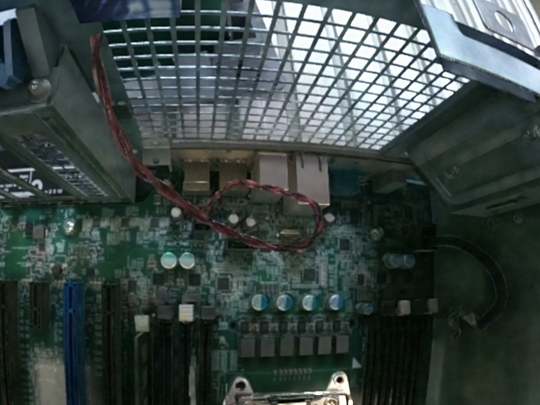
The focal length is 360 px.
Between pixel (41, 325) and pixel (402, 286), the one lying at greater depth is pixel (402, 286).
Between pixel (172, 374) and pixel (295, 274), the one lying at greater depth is pixel (295, 274).
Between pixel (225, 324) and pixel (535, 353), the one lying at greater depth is pixel (225, 324).
